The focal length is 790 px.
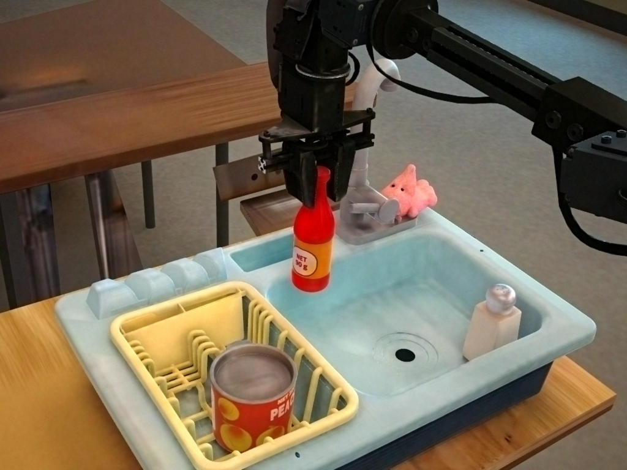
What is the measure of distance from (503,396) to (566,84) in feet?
1.152

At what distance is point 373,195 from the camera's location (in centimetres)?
74.5

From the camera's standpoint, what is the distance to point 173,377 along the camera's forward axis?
64.2 cm

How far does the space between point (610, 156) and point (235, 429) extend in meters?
0.348

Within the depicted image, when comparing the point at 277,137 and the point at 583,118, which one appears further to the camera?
the point at 277,137

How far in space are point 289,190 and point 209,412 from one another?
188mm

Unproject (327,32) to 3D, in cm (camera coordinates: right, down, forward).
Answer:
(0.9, -12.8, 49.7)

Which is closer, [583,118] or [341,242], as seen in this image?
[583,118]

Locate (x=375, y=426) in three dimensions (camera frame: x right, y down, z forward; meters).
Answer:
(0.045, 0.137, 0.566)

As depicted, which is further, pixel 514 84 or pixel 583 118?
pixel 514 84

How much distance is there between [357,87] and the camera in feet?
2.362

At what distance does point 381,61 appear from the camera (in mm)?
735

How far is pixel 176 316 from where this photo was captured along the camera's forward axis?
0.649 metres

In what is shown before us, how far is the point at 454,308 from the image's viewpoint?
78.0cm

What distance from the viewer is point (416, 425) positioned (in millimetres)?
579

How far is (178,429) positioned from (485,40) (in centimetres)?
32.3

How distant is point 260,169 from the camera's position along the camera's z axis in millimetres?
582

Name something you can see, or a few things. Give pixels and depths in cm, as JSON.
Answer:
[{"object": "gray faucet knob", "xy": [388, 205], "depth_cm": 73.4}, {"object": "pink toy", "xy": [406, 192], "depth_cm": 78.4}, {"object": "yellow dish rack", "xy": [181, 318], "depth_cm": 65.2}]
